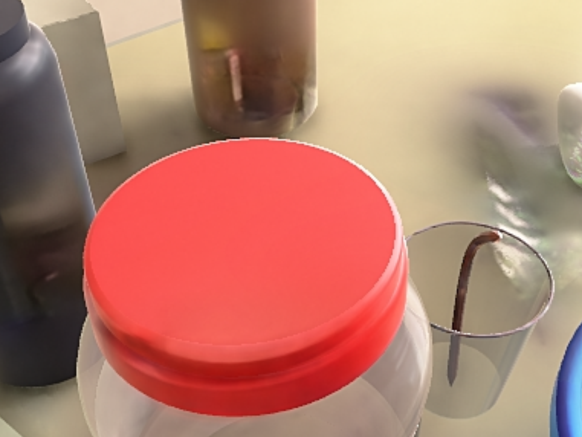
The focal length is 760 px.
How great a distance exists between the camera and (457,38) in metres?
0.805

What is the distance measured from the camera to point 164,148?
66.4 centimetres

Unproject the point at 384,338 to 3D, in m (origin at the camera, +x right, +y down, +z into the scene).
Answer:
(0.032, 0.041, 0.263)

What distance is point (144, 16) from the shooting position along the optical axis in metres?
1.714

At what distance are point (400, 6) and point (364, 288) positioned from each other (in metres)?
0.680

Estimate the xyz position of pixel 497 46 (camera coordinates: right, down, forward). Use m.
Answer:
(0.218, -0.181, 0.790)

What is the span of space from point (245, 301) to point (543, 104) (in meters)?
0.535

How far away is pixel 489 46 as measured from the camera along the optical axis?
2.593 ft

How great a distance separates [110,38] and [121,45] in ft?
3.046

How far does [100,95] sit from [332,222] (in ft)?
1.297

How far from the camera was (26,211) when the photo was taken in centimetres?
39.0

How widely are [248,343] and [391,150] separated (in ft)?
1.441

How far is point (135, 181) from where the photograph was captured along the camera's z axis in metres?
0.300

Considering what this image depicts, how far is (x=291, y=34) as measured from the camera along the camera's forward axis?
614mm

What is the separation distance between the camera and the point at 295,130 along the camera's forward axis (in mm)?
680

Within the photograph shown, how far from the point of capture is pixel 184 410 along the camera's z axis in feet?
0.832

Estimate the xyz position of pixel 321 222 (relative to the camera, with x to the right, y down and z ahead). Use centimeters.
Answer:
(1.1, 0.1, 27.7)
